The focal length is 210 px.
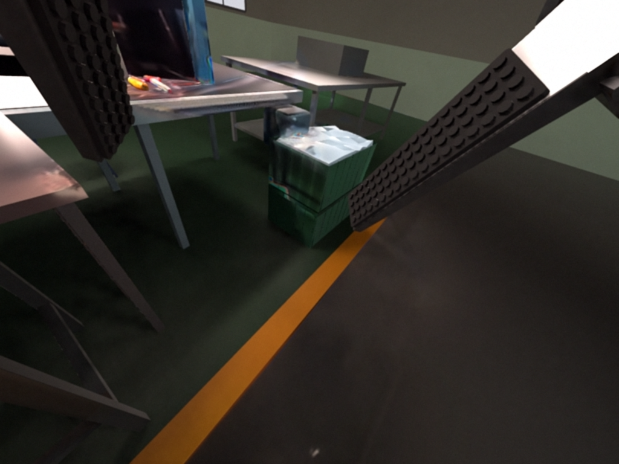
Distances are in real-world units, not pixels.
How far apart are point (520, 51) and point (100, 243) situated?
78.9cm

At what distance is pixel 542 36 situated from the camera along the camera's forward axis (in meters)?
0.052

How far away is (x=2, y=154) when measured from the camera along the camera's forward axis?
0.381m

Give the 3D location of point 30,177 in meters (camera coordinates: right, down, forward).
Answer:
(-0.464, -0.090, 0.348)

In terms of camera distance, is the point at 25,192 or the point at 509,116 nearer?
the point at 509,116

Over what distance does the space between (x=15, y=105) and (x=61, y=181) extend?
45.0 cm

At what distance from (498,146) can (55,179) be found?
57.1 cm

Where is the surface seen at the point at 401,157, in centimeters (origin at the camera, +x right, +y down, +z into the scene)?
(3.7, -3.0, 8.4)

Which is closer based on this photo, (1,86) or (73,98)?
(73,98)

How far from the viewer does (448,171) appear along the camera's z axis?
0.069m

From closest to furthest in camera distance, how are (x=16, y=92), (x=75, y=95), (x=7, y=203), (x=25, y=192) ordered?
(x=75, y=95), (x=7, y=203), (x=25, y=192), (x=16, y=92)

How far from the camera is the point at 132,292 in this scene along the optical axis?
0.698 metres

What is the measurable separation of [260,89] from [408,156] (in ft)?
4.369

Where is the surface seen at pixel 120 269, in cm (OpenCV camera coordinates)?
(-56.8, 11.2, 62.9)

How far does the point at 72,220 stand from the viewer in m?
0.483

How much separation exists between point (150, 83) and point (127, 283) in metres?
0.820

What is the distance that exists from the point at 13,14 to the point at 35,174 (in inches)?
20.73

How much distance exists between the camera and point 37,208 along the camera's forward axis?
326 mm

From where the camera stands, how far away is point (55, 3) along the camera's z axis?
0.120 feet

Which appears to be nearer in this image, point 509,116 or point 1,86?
point 509,116

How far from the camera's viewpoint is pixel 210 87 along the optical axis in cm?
98.4

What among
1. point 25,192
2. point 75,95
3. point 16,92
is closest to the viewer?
point 75,95

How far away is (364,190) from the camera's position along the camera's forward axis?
10.0cm
